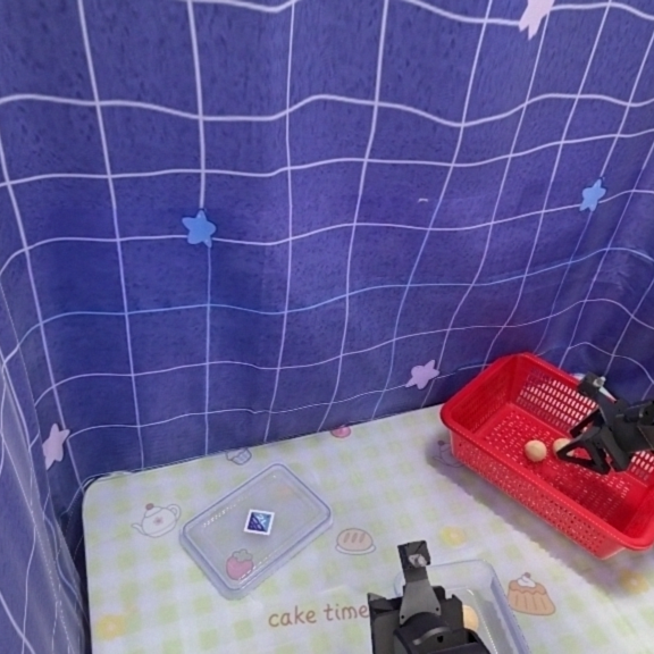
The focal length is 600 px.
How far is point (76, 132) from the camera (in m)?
0.617
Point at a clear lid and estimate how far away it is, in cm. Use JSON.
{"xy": [240, 528], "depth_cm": 89.5}
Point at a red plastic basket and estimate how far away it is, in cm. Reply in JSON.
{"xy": [471, 422], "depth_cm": 107.1}
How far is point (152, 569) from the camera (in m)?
0.859
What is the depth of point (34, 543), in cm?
51.8
